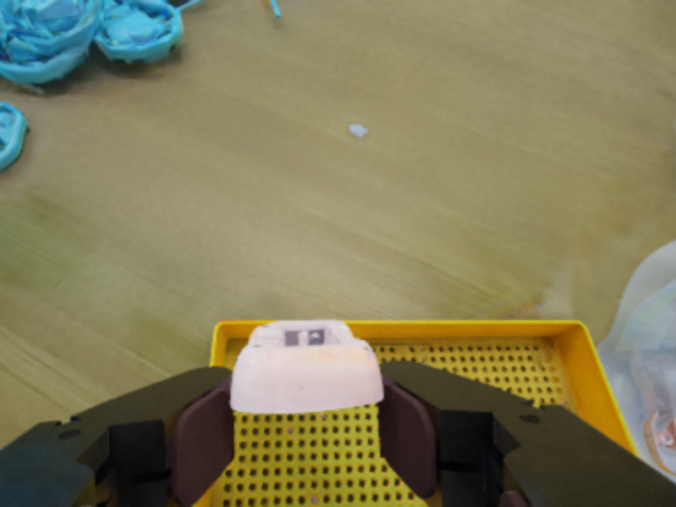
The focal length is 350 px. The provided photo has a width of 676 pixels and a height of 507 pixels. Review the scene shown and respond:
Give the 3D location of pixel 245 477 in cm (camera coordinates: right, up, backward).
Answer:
(-5.4, -12.9, -19.9)

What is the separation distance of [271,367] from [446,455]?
58mm

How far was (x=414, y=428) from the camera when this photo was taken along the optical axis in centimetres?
11.2

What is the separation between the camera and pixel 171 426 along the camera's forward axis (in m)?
0.101

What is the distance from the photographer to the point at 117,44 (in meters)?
0.358

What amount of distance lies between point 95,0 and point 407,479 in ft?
1.536

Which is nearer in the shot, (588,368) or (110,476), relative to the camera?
(110,476)

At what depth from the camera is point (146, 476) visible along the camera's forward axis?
10.0 cm

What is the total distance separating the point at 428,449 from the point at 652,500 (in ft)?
0.169

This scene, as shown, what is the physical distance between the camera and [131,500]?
0.315 feet

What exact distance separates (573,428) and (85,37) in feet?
1.496

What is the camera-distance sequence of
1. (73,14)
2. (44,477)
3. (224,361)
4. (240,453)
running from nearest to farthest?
(44,477)
(240,453)
(224,361)
(73,14)

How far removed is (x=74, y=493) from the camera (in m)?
0.066

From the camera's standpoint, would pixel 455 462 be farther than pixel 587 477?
Yes

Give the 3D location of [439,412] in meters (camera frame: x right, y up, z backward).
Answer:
(0.029, -0.046, -0.105)

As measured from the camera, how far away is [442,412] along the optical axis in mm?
105

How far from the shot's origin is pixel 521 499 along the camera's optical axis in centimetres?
7.0
